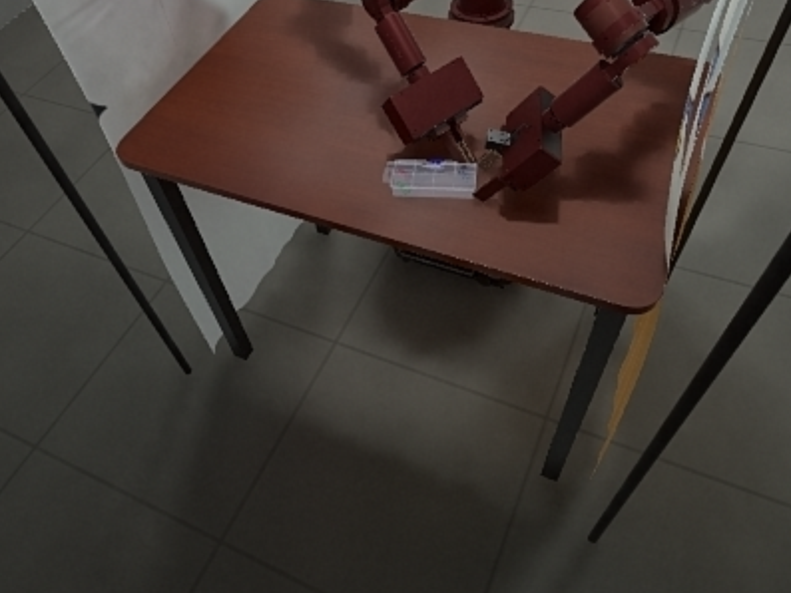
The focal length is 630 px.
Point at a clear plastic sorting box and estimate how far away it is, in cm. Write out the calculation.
Location: (417, 178)
Edges: (382, 176), (476, 179)
Size in the image = sqrt((476 - 382)**2 + (179 - 176)**2) = 94 px
Physical size ~ 15.8 cm
Depth = focal length * physical size / size in the image = 630 * 15.8 / 94 = 105.9 cm
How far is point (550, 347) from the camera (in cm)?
170.0
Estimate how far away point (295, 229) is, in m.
2.045
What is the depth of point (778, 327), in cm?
166.5
